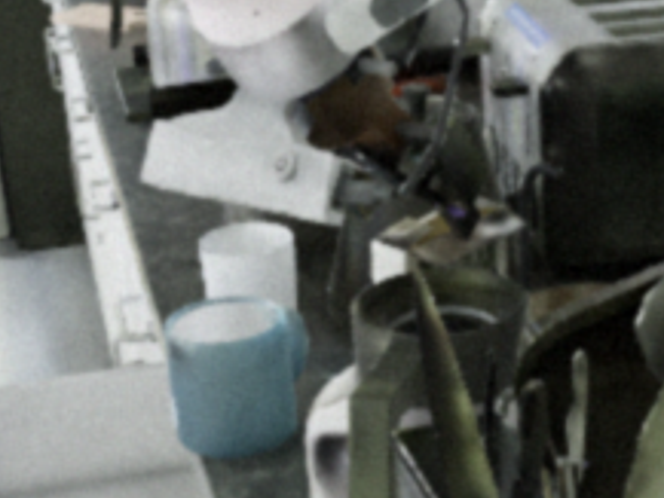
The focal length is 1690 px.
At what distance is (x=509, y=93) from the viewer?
1.356m

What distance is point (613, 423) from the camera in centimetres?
83.8

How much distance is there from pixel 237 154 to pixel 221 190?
22 millimetres

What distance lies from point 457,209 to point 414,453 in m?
0.228

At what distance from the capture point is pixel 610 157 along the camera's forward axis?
133.5cm

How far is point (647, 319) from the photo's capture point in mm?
740

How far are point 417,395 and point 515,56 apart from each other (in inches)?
23.17

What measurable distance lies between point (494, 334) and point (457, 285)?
79 millimetres

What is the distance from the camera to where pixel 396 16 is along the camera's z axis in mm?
896

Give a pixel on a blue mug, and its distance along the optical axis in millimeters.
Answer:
(246,343), 1101 millimeters

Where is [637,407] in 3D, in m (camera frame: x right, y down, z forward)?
(0.152, 0.079, 0.838)

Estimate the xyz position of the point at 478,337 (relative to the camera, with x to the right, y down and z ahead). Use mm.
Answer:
(78, 47, 894)

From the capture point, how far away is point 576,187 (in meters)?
1.342

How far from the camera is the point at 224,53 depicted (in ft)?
2.921

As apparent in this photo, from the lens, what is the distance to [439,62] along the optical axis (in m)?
1.910
